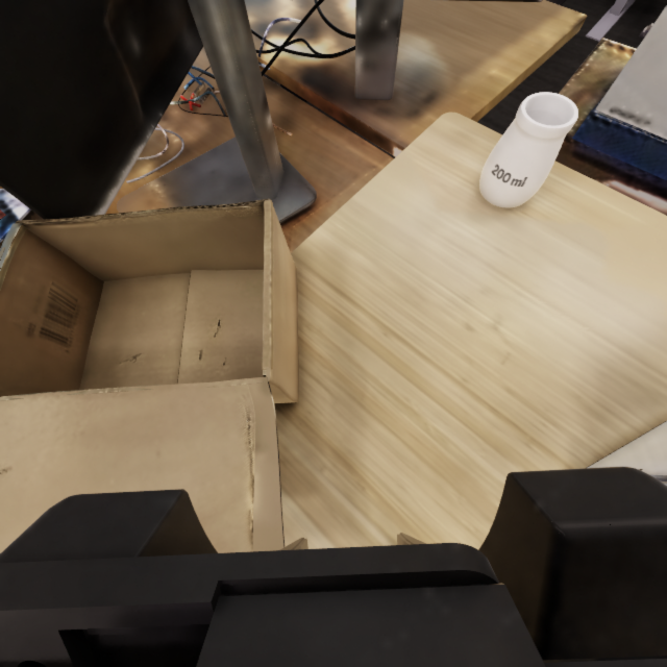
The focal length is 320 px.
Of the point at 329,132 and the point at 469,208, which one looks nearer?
the point at 469,208

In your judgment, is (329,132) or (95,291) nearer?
(95,291)

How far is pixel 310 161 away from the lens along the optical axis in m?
0.558

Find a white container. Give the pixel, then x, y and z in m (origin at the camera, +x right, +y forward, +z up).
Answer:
[549,114], at (0.224, 0.327, 0.227)

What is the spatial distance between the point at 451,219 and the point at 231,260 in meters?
0.266

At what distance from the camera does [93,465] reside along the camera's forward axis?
8.27 inches

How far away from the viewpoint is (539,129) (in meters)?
0.300

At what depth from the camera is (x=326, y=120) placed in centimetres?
59.4

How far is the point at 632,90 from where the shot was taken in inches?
19.68

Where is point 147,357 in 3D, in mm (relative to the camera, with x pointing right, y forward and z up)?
(-194, 330, -26)

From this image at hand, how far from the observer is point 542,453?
0.942 ft

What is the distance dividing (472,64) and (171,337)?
0.705 metres

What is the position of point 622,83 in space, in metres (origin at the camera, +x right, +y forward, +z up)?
(0.459, 0.502, 0.396)

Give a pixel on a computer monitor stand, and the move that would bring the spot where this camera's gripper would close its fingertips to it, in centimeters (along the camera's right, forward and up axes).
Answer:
(383,17), offset (6.3, 31.6, 54.6)

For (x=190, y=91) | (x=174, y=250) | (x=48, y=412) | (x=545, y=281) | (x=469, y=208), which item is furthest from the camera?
(x=190, y=91)

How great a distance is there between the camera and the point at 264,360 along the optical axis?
220mm

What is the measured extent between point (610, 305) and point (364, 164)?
41.6 centimetres

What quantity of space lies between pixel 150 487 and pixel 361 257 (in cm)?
29.5

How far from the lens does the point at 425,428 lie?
300 mm
